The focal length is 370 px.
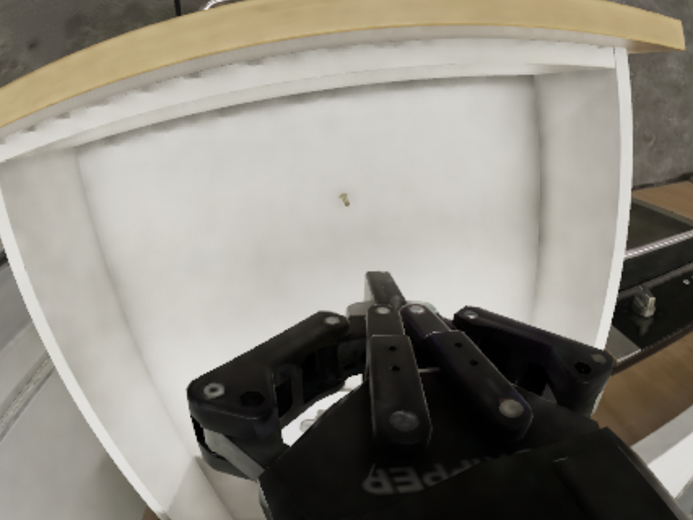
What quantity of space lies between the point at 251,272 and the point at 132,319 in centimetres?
11.9

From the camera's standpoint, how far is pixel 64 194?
206 millimetres

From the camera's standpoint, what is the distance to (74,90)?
107 mm

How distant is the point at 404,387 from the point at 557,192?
247mm

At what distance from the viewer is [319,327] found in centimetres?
11.5

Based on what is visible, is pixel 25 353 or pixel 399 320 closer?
pixel 399 320

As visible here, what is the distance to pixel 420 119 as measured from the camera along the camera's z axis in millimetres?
249

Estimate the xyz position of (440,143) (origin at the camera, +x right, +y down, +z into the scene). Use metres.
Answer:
(0.070, -0.084, 0.257)

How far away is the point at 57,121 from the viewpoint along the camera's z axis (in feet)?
0.441

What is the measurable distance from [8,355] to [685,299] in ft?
2.772

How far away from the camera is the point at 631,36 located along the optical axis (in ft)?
0.409

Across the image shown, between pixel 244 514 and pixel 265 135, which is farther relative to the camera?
pixel 244 514

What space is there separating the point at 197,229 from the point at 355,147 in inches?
5.16

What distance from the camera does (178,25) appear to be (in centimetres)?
10.6

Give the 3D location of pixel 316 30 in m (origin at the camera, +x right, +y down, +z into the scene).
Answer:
(-0.009, -0.082, 0.114)

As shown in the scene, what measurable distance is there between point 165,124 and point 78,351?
17.4cm

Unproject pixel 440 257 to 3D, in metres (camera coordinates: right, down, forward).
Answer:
(0.075, -0.001, 0.292)

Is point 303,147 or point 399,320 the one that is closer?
point 399,320

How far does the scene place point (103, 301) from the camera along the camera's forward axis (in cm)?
24.6

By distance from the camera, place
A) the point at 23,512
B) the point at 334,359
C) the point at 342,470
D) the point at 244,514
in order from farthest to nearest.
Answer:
the point at 244,514 → the point at 23,512 → the point at 334,359 → the point at 342,470

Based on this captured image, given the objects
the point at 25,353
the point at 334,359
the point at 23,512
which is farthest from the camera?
the point at 25,353

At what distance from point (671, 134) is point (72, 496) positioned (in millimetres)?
1939

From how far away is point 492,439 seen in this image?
0.072m
